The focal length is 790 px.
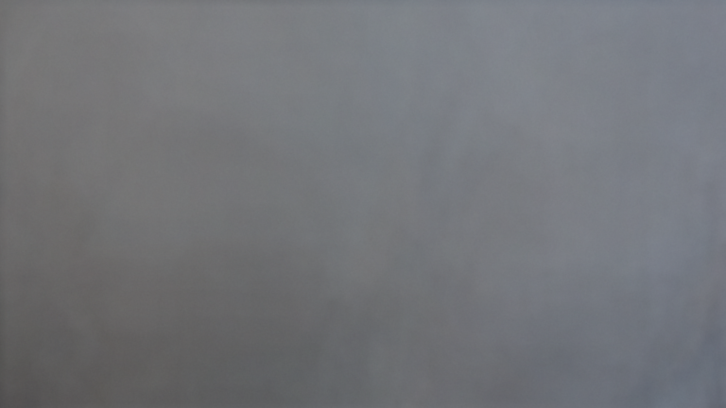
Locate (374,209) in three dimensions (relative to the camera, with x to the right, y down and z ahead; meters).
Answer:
(0.001, 0.000, 0.047)

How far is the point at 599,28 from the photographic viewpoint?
0.167 ft

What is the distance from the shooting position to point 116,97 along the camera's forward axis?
4.9cm

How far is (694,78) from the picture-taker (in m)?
0.052

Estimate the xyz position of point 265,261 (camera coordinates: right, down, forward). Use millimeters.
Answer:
(-6, 3, 47)

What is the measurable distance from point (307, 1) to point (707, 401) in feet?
0.124

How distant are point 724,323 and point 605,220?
1.2 centimetres

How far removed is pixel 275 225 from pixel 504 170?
0.56 inches

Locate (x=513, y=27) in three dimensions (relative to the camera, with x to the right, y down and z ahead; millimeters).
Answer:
(9, -11, 50)

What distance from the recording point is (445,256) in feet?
0.155

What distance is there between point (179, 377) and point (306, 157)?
0.60 inches

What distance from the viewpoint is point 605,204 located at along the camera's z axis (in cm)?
5.1

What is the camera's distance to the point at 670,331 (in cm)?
5.3

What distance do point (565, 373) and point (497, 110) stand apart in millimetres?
17

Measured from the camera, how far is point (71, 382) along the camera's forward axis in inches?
1.86

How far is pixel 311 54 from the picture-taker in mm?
49

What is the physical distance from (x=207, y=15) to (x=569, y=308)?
29mm

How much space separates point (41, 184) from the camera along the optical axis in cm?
4.8
